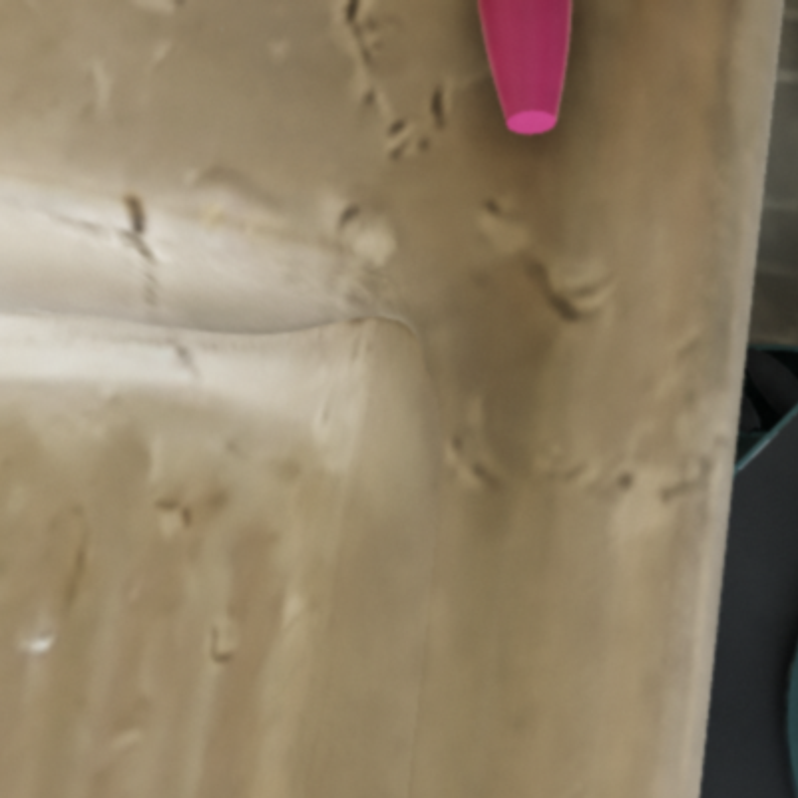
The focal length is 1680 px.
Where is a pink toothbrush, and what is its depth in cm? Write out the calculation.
Pixel: (532, 74)
Edge pixels: (489, 66), (564, 66)
Span in the image = 564 − 489 = 75 px
Physical span ≈ 1.1 cm
Depth = focal length × physical span ÷ span in the image = 1680 × 1.1 ÷ 75 = 24.6 cm
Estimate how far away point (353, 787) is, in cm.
23.3
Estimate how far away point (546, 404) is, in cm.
24.0
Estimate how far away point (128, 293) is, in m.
0.278
